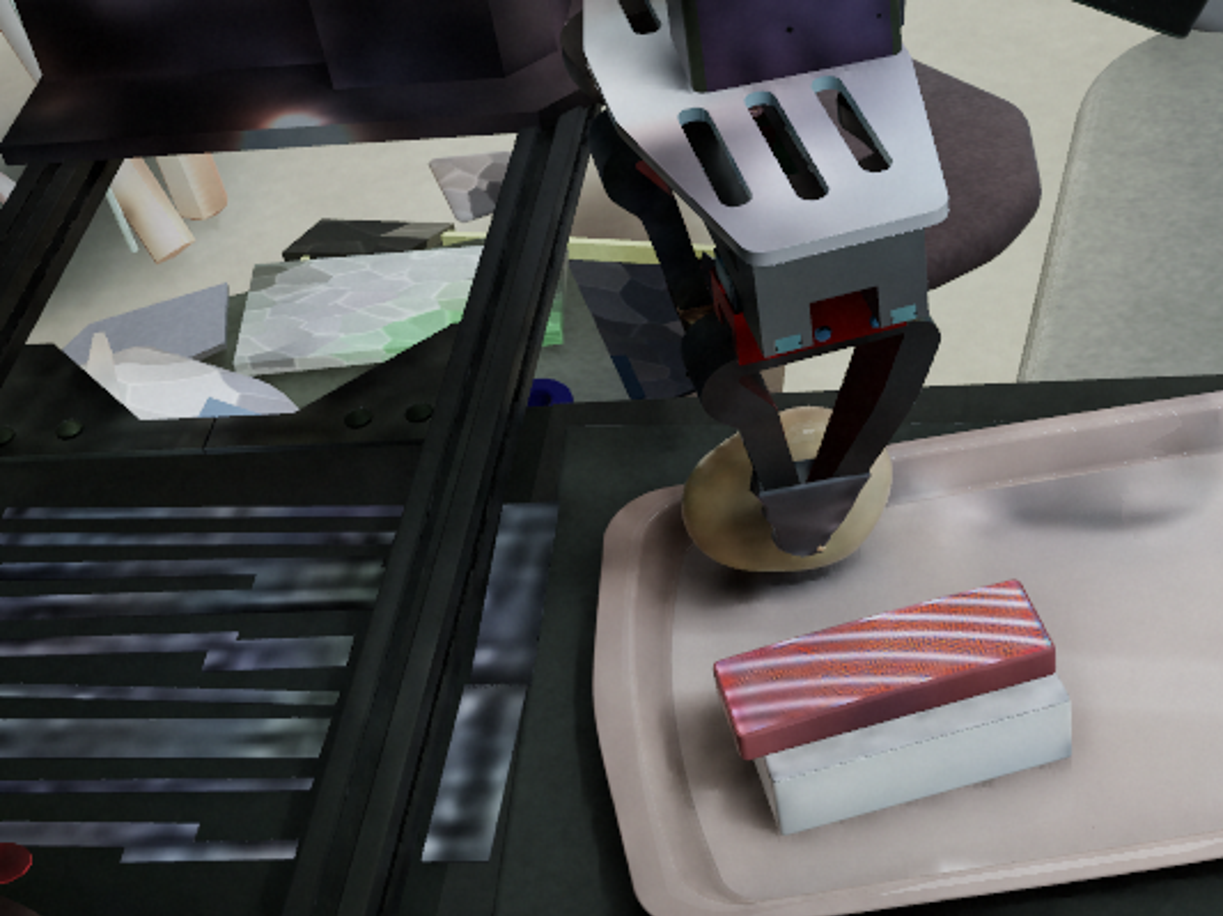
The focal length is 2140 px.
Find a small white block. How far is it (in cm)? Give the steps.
Location: (928, 756)
Edges: (769, 798), (1071, 712)
Span in pixels = sqrt((1071 - 769)^2 + (798 - 712)^2) = 314 px
Real span: about 7.2 cm
Depth = focal length * real span / span in pixels = 2140 * 7.2 / 314 = 49.1 cm
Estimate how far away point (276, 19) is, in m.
0.738
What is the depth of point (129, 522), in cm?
61.5
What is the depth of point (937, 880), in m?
0.466
